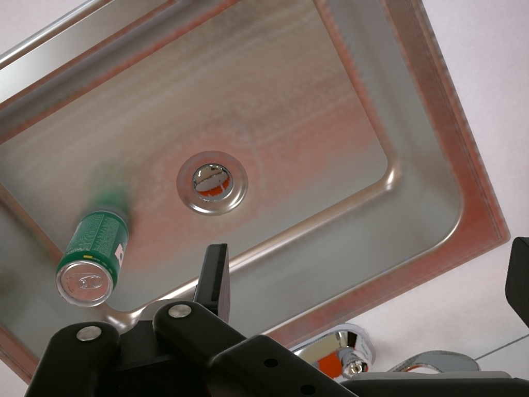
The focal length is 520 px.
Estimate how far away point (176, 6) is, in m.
0.415
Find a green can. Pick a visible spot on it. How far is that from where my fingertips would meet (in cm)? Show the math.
Where the fingertips would meet: at (361, 249), depth ≈ 17.1 cm
Green can: at (93, 281), depth ≈ 47.9 cm
Ahead = object depth − fingertip depth = 47.9 − 17.1 = 30.8 cm
Right of the fingertips ≈ -18.9 cm
Down from the fingertips ≈ 6.0 cm
Straight-line distance = √(ahead² + right² + down²) = √(30.8² + (-18.9)² + 6.0²) = 36.6 cm
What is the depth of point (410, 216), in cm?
53.3
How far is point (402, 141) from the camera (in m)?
0.533
